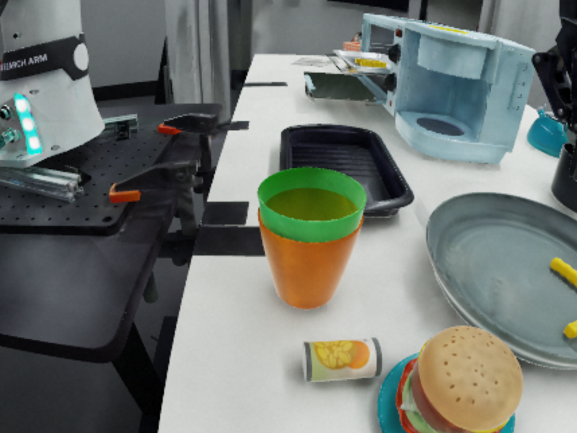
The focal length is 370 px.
The light blue boxy toy seen at (x=432, y=110) is how far from the camera?
a. 7.7 centimeters
b. 31.4 centimeters
c. 63.3 centimeters
d. 15.6 centimeters
-> c
nearer the camera? the orange cup seen at (x=316, y=270) or the toy hamburger seen at (x=472, y=401)
a. the orange cup
b. the toy hamburger
-> b
Is it the case that the surface at (x=257, y=63) lies farther from the camera than the surface at (x=499, y=98)?
a. Yes
b. No
-> a
Tell me which of the surface at (x=378, y=328) and the surface at (x=137, y=178) sits nearer to the lens.
a. the surface at (x=137, y=178)
b. the surface at (x=378, y=328)
-> b
How far is the surface at (x=478, y=129) from me, looking through this camera?
a. 112.3 centimeters
b. 54.3 centimeters
c. 12.7 centimeters
d. 26.2 centimeters
-> b
Which is at less depth: the surface at (x=421, y=386) or the surface at (x=344, y=429)?
a. the surface at (x=421, y=386)
b. the surface at (x=344, y=429)
-> a
